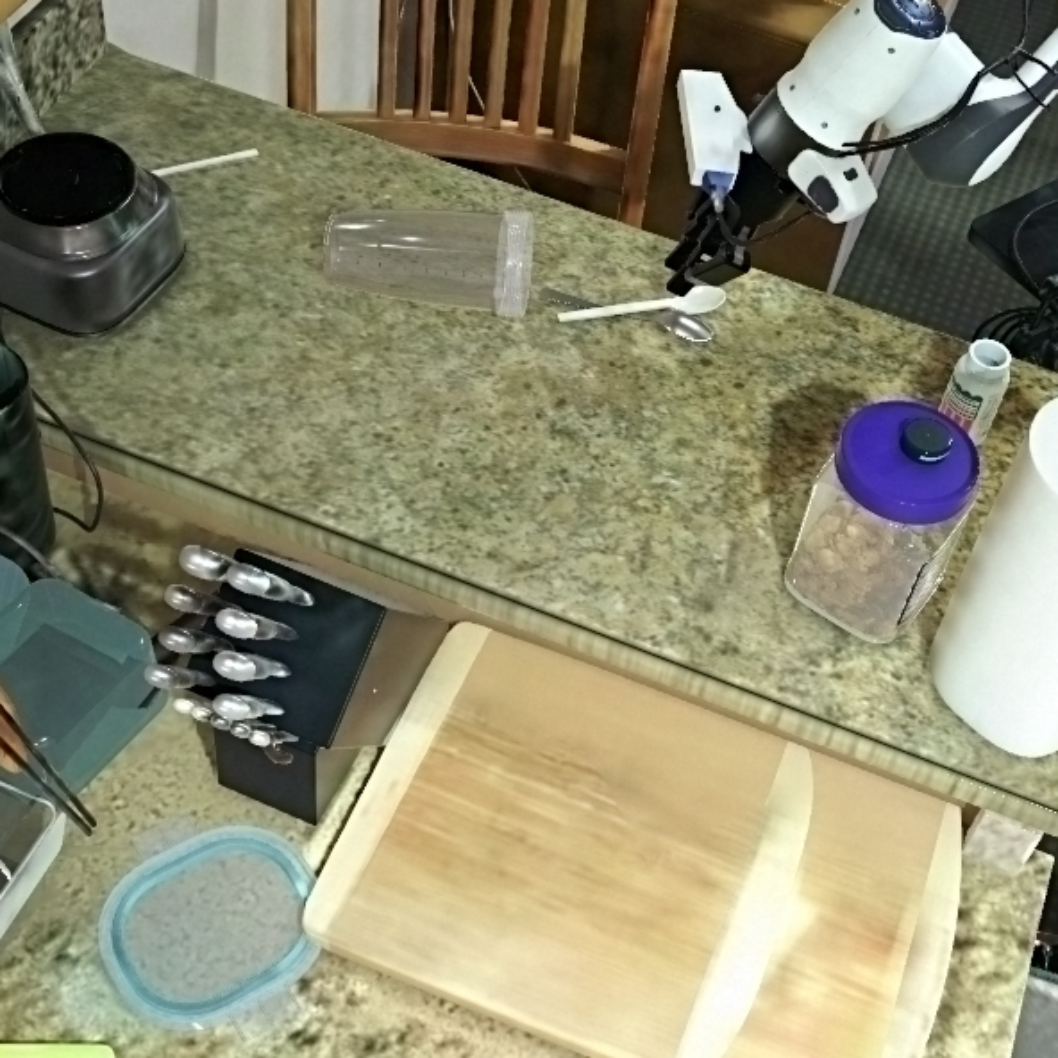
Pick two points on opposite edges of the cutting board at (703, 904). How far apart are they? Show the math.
Physical span ~ 49.2 cm
Edge pixels: (371, 776), (941, 996)
Span in the image = sqrt((941 - 371)**2 + (996 - 776)**2) = 611 px
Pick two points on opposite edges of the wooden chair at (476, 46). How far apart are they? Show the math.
Physical span ~ 46.5 cm
Edge pixels: (286, 16), (664, 76)
Span in the image = sqrt((664 - 286)**2 + (76 - 16)**2) = 383 px
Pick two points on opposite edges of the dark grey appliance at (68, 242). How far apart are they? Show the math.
Physical span ~ 17.9 cm
Edge pixels: (19, 316), (128, 155)
Span in the image = sqrt((128 - 19)**2 + (316 - 155)**2) = 194 px
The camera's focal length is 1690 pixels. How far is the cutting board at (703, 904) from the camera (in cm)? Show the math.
Distance = focal length * physical span / span in the image = 1690 * 49.2 / 611 = 136.1 cm
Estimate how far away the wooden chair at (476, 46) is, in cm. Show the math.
Distance = focal length * physical span / span in the image = 1690 * 46.5 / 383 = 205.2 cm
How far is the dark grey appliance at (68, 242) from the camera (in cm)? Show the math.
Distance = focal length * physical span / span in the image = 1690 * 17.9 / 194 = 155.9 cm
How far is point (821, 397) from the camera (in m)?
1.621
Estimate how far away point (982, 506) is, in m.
1.555
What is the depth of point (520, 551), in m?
1.460
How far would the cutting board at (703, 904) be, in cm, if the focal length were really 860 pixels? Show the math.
Distance = focal length * physical span / span in the image = 860 * 49.2 / 611 = 69.3 cm
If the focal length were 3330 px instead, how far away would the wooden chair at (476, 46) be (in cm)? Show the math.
Distance = focal length * physical span / span in the image = 3330 * 46.5 / 383 = 404.3 cm
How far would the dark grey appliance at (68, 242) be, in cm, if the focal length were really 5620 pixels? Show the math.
Distance = focal length * physical span / span in the image = 5620 * 17.9 / 194 = 518.5 cm
